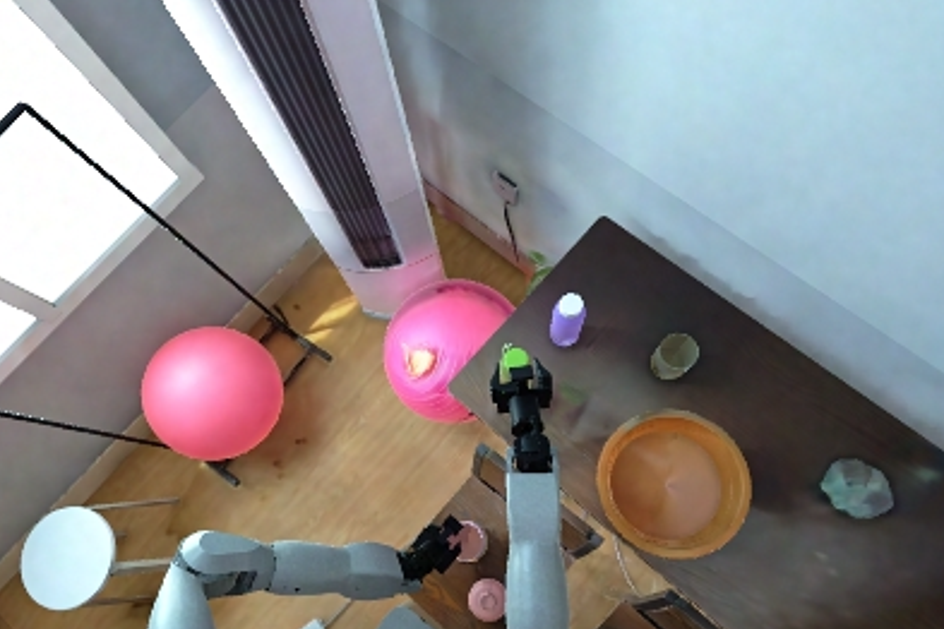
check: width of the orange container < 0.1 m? No.
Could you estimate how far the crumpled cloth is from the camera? From where the picture was taken, the crumpled cloth is about 1.24 m away.
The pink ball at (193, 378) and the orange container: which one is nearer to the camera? Comparing the pink ball at (193, 378) with the orange container, the nearer to the camera is the orange container.
